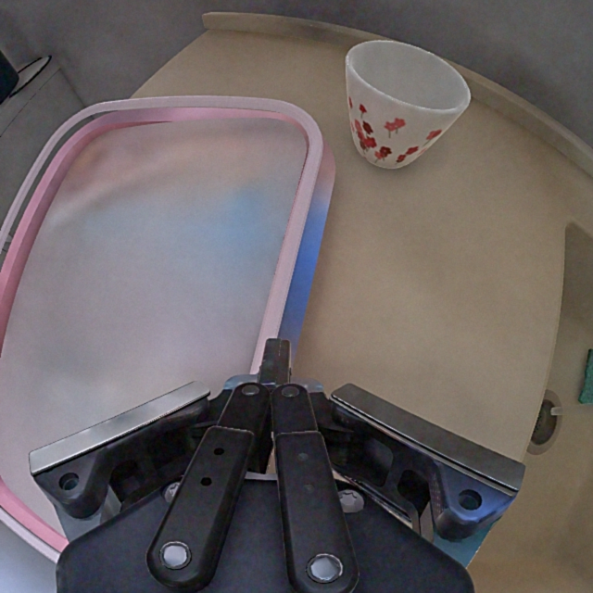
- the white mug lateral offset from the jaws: right 0.102m
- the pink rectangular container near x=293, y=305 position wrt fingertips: right 0.006m, up 0.014m and forward 0.031m
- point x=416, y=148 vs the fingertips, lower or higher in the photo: higher
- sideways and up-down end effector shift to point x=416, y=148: right 0.095m and up 0.110m
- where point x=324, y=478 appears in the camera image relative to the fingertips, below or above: below
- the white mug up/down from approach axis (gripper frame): up 0.175m
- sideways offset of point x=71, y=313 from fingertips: left 0.135m
